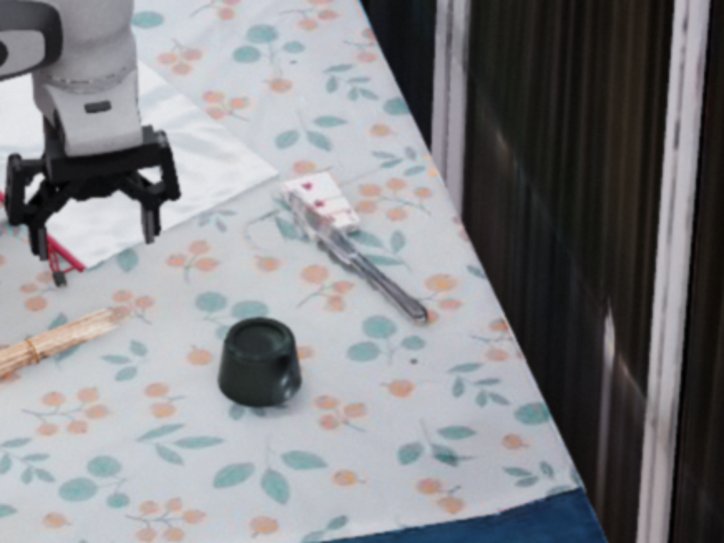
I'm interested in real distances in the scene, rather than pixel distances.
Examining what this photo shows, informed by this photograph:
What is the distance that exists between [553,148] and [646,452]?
0.340 metres

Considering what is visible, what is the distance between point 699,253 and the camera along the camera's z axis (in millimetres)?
4186

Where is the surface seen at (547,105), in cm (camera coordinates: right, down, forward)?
(19.4, -17.4, 451.2)

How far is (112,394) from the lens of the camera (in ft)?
12.934

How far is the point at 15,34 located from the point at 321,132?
824 mm

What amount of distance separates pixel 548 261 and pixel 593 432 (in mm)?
189

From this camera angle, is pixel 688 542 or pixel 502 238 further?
pixel 502 238

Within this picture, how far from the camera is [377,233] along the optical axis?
412.1cm

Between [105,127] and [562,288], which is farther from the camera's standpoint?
[562,288]

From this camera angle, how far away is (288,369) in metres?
3.921

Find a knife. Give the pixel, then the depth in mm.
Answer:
(417, 311), 4017 mm

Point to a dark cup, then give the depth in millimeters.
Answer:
(254, 366), 3905 millimeters

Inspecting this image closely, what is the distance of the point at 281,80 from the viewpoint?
14.116 ft

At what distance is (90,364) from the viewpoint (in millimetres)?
3974

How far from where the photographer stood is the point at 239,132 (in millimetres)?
4239

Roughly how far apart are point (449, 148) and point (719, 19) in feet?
2.804

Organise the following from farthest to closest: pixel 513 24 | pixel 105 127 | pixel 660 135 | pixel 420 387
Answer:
1. pixel 513 24
2. pixel 660 135
3. pixel 420 387
4. pixel 105 127

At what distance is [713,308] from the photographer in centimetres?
420.6

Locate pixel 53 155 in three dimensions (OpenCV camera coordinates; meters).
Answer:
(-0.252, -0.095, 3.517)
